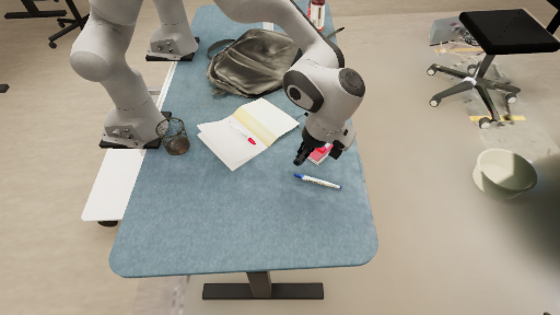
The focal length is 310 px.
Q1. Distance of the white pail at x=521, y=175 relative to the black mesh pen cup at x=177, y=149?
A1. About 1886 millimeters apart.

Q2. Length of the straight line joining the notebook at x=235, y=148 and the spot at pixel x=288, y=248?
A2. Straight line: 376 millimeters.

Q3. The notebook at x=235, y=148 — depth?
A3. About 1027 millimeters.

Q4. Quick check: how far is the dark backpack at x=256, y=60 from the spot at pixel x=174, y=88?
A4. Around 349 millimeters, point to point.

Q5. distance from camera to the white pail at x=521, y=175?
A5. 1796 millimeters.

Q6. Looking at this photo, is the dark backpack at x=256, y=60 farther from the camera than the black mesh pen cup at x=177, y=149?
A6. yep

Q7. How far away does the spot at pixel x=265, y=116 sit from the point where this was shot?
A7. That's 1127 millimeters.

